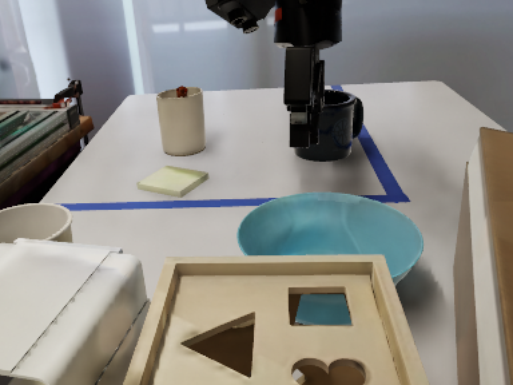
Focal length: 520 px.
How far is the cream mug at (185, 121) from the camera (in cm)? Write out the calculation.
Real size ≈ 7.6 cm
Opposite edges: (159, 123), (204, 120)
Apparent size = √((204 - 159)² + (123 - 120)²) = 45 px
Distance from the camera = focal length · real size / apparent size = 520 · 7.6 / 45 = 87.8 cm
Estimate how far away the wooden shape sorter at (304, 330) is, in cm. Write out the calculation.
Real size ≈ 12.0 cm
Opposite edges: (162, 330), (383, 330)
Apparent size = 383 - 162 = 221 px
Distance from the camera = focal length · real size / apparent size = 520 · 12.0 / 221 = 28.2 cm
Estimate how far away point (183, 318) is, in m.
0.297
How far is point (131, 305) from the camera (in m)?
0.340
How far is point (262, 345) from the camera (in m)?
0.273
